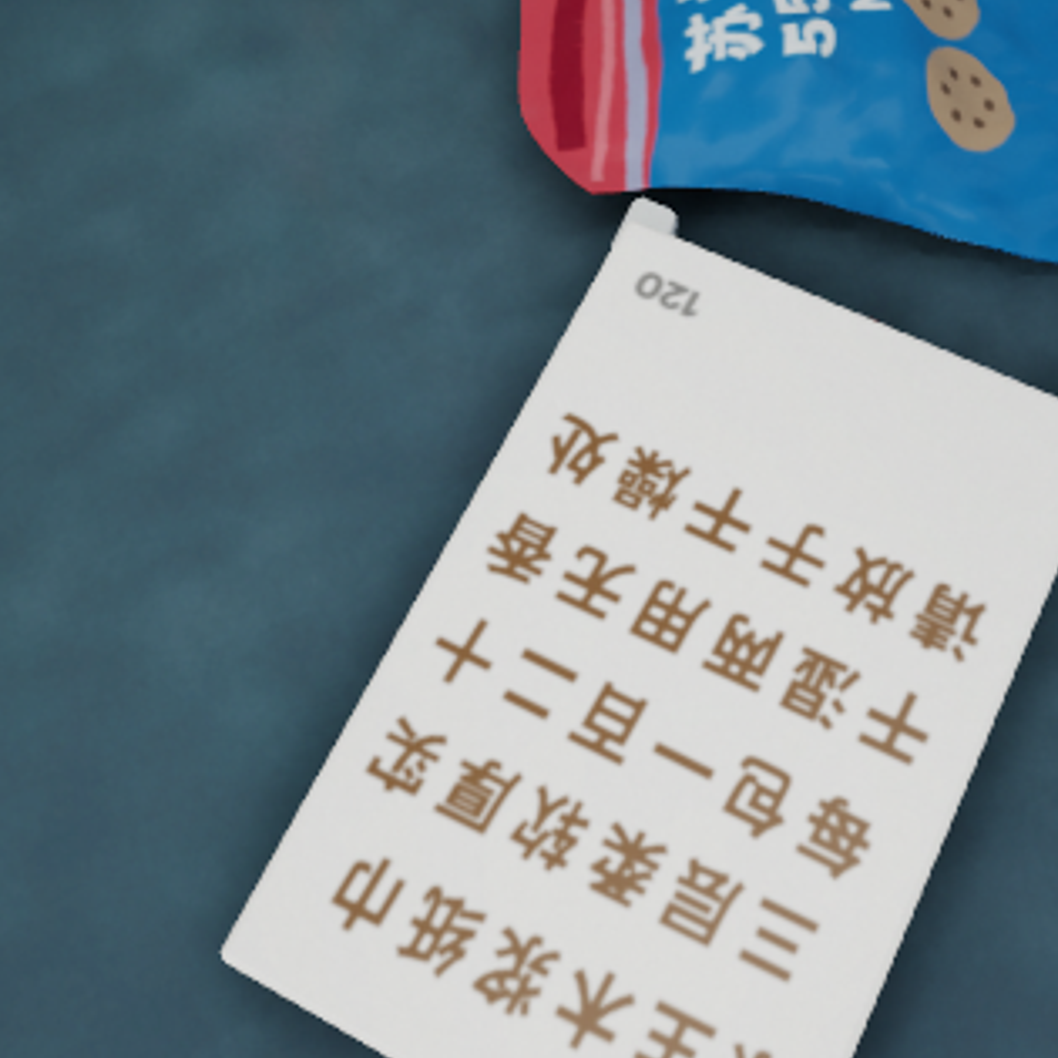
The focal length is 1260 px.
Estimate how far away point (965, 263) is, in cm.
24.2
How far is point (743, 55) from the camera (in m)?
0.232
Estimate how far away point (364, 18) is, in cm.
26.5
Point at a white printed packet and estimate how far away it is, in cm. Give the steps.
Position in the image: (673, 898)
Edge pixels: (403, 623), (940, 851)
Size in the image = √((940 − 403)² + (851 − 623)²) = 583 px
Physical size ≈ 9.4 cm
Depth = focal length × physical size ÷ size in the image = 1260 × 9.4 ÷ 583 = 20.3 cm
